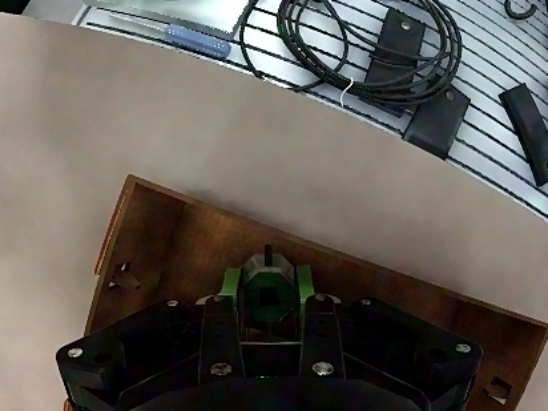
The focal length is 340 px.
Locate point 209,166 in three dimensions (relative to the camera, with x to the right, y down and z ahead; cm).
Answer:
(-4.5, -2.7, 23.1)

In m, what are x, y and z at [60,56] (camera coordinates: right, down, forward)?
(-0.185, -0.131, 0.233)

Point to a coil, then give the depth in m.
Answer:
(363,91), 0.371 m

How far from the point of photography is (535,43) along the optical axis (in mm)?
420

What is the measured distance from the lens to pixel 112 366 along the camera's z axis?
8.1 centimetres

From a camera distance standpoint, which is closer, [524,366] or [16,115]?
[524,366]

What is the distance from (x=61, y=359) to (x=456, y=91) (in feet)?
1.578

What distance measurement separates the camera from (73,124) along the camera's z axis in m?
0.229

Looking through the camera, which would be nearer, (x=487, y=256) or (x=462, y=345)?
(x=462, y=345)

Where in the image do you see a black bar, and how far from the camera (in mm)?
(535, 141), 392 mm

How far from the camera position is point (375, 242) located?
231mm

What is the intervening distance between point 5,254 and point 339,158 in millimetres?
282

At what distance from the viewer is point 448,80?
0.385m

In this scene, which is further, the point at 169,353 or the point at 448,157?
the point at 448,157

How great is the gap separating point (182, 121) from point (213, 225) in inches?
3.09

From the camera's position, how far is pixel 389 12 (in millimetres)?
395

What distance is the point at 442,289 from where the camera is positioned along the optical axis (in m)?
0.132

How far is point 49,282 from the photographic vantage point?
219mm

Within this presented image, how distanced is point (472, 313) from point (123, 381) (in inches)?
8.90
